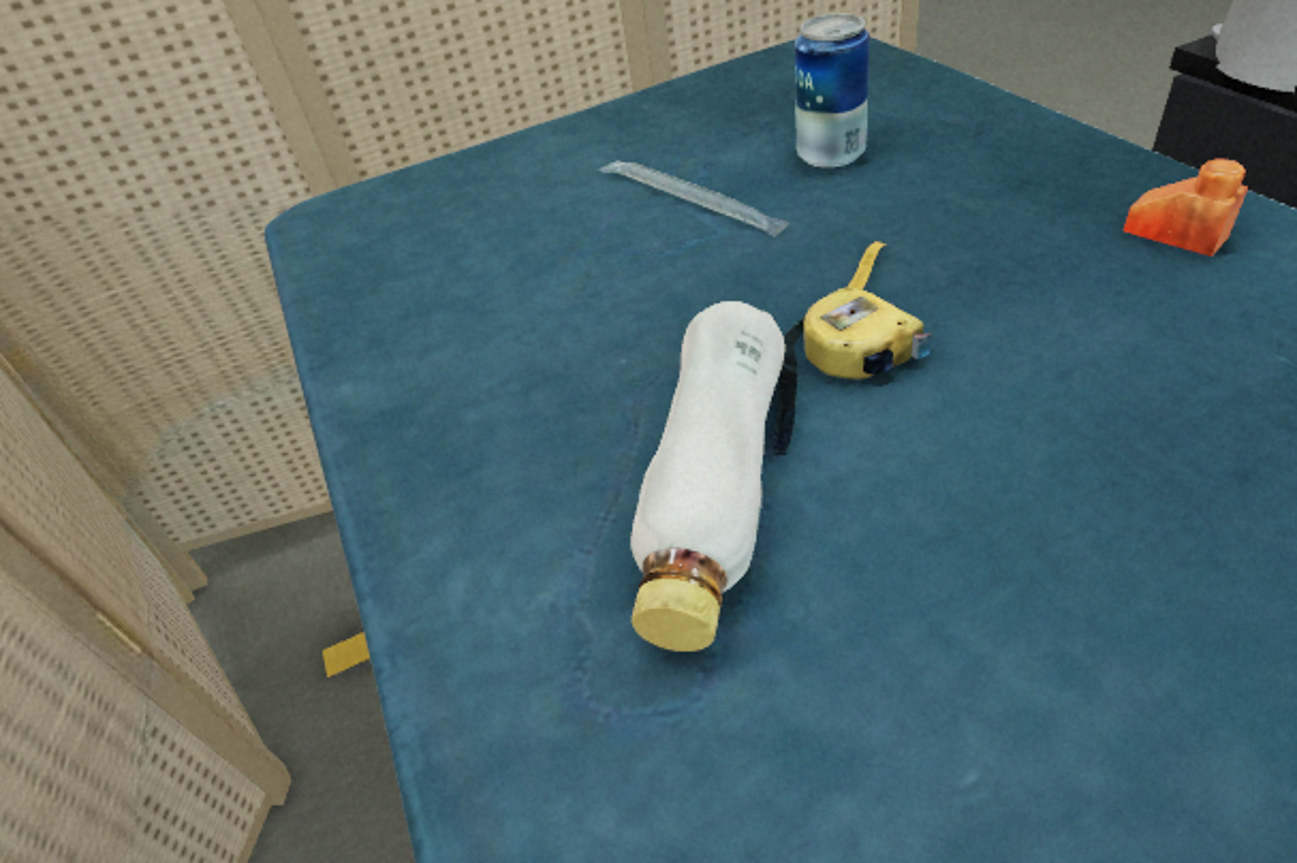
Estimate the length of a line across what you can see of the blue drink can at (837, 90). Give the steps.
Physical size ≈ 6.1 cm
Edges: (795, 90), (867, 90)
Size in the image = 867 − 795 = 72 px
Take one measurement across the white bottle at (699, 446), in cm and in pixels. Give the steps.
Physical size ≈ 5.5 cm
Edges: (662, 439), (762, 460)
Size in the image = √((762 − 662)² + (460 − 439)²) = 102 px
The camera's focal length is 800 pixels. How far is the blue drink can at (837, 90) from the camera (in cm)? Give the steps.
Distance from the camera = focal length × physical size / size in the image = 800 × 6.1 / 72 = 67.8 cm
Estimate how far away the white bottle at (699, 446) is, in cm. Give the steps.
Distance from the camera = focal length × physical size / size in the image = 800 × 5.5 / 102 = 43.1 cm
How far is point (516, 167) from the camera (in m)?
0.821
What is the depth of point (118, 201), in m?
1.037
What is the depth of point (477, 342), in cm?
61.2
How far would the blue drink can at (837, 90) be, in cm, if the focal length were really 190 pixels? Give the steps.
Distance from the camera = focal length × physical size / size in the image = 190 × 6.1 / 72 = 16.1 cm
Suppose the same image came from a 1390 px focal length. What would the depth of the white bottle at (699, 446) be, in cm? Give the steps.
Distance from the camera = focal length × physical size / size in the image = 1390 × 5.5 / 102 = 75.0 cm
